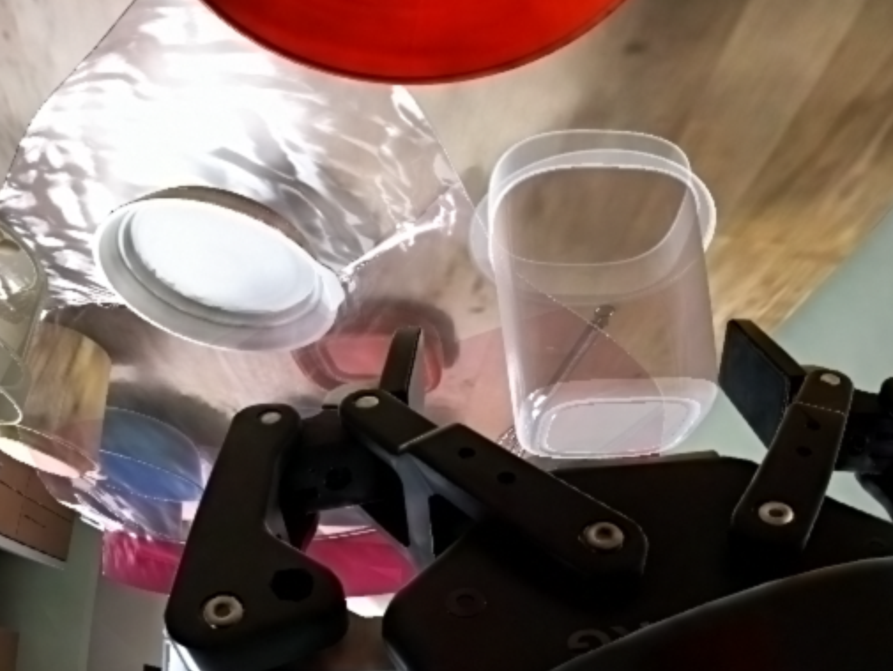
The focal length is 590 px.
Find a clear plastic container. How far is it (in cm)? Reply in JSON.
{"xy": [633, 351], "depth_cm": 12.9}
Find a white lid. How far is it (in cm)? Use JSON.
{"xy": [144, 255], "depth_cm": 20.2}
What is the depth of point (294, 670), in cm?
6.0
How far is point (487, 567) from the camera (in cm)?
7.3
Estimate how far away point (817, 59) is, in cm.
14.1
